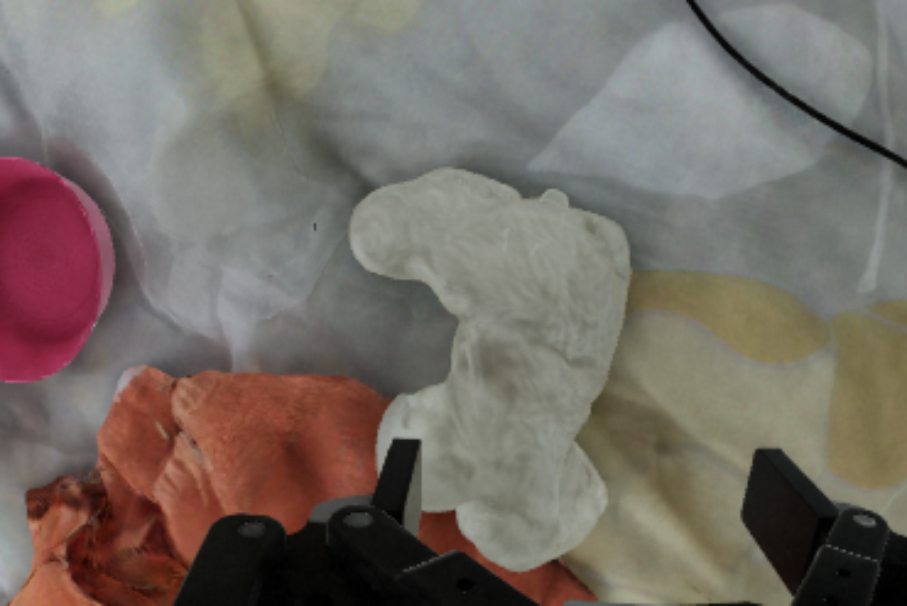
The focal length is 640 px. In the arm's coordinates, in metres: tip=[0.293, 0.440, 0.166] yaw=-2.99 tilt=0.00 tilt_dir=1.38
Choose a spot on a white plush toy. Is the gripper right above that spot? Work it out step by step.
White plush toy: at (560, 288)
Going straight down, the gripper lands at: (554, 368)
Offset right in the picture ≈ 0.000 m
Offset up in the picture ≈ 0.031 m
Picture right, in the arm's axes = (cos(yaw), sin(yaw)) = (cos(-2.99), sin(-2.99)) = (-0.989, -0.151)
Picture up, in the arm's axes = (-sin(yaw), cos(yaw)) = (0.151, -0.989)
Move = offset right · picture right + offset up · picture up = 0.000 · (-0.989, -0.151) + 0.031 · (0.151, -0.989) = (0.005, -0.031) m
Target = tip + move = (0.293, 0.440) + (0.005, -0.031) = (0.298, 0.409) m
Distance to move = √(0.005² + (-0.031)²) = 0.031 m
Lined up (within 0.02 m)? 0.031 ≥ 0.02, so no
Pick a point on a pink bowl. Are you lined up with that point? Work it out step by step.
Pink bowl: at (13, 231)
Going straight down, the gripper lands at: (554, 368)
Offset right in the picture ≈ -0.305 m
Offset up in the picture ≈ 0.044 m
Picture right, in the arm's axes = (cos(yaw), sin(yaw)) = (cos(-2.99), sin(-2.99)) = (-0.989, -0.151)
Picture up, in the arm's axes = (-sin(yaw), cos(yaw)) = (0.151, -0.989)
Move = offset right · picture right + offset up · picture up = -0.305 · (-0.989, -0.151) + 0.044 · (0.151, -0.989) = (0.308, 0.003) m
Target = tip + move = (0.293, 0.440) + (0.308, 0.003) = (0.601, 0.443) m
Distance to move = √(0.308² + 0.003²) = 0.308 m
Lined up (within 0.02 m)? 0.308 ≥ 0.02, so no
